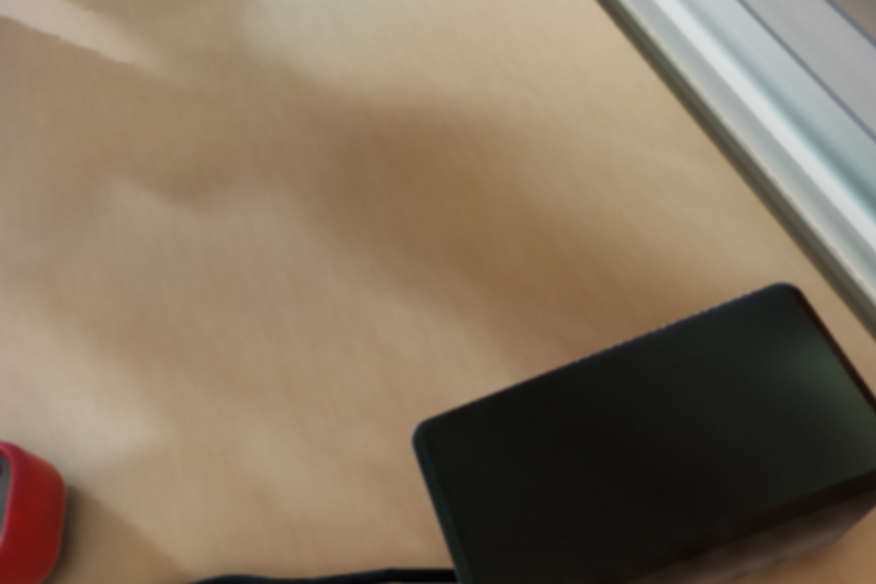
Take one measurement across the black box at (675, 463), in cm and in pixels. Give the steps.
Real span ≈ 14.0 cm
Opposite edges: (449, 552), (868, 388)
Apparent span = √((868 - 449)² + (552 - 388)²) = 450 px
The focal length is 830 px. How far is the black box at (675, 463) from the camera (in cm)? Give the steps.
Distance = focal length · real span / apparent span = 830 · 14.0 / 450 = 25.8 cm
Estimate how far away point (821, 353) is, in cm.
26.4
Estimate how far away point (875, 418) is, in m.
0.251
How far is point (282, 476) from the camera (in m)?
0.400
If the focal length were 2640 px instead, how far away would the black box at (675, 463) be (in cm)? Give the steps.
Distance = focal length · real span / apparent span = 2640 · 14.0 / 450 = 82.1 cm
